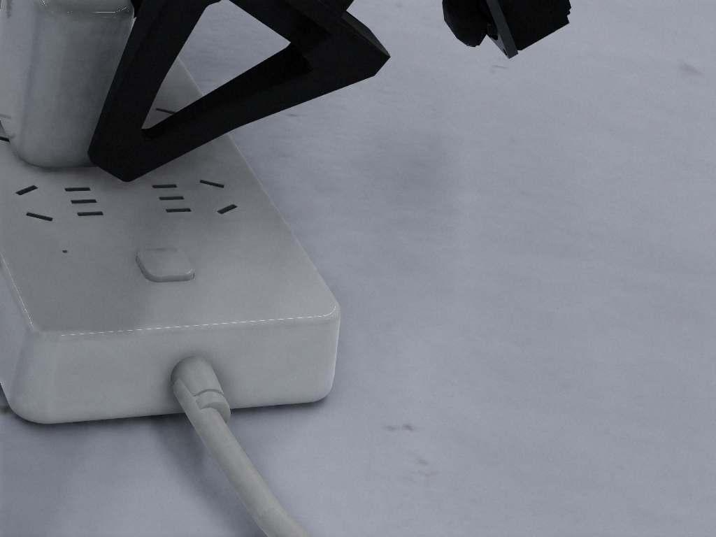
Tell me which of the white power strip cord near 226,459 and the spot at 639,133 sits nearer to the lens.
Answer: the white power strip cord near 226,459
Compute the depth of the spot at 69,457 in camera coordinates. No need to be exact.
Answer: 0.51 metres
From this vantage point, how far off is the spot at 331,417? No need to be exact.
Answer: 0.55 metres
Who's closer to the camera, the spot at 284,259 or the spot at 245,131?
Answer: the spot at 284,259
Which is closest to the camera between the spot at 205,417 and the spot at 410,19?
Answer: the spot at 205,417
